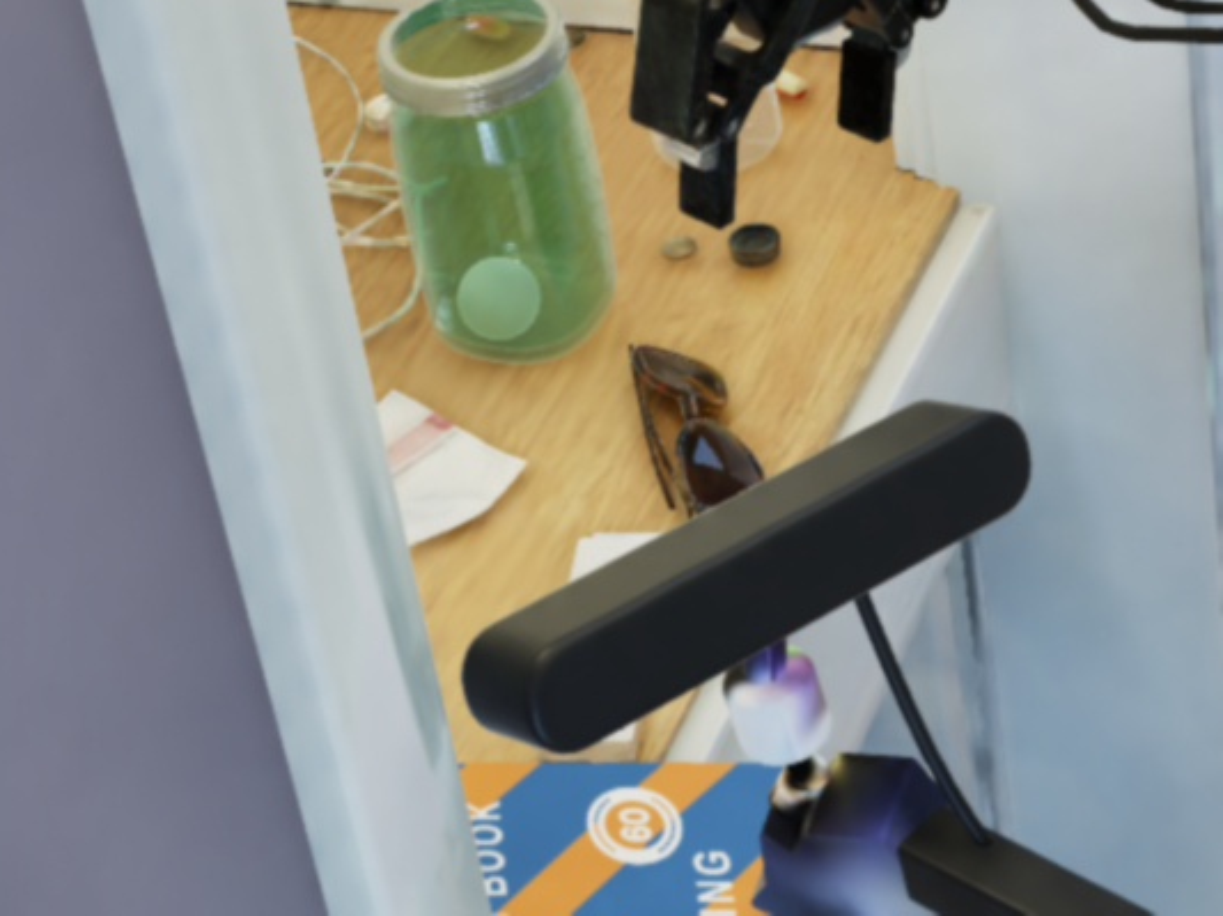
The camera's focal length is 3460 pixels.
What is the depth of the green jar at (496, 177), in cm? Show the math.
True size ≈ 9.6 cm
Opposite edges: (399, 197), (598, 157)
Size in the image = √((598 − 399)² + (197 − 157)²) = 203 px
Distance = focal length × true size ÷ size in the image = 3460 × 9.6 ÷ 203 = 163.6 cm
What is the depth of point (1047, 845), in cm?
200.9
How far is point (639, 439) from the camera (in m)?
1.61
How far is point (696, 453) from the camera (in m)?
1.57
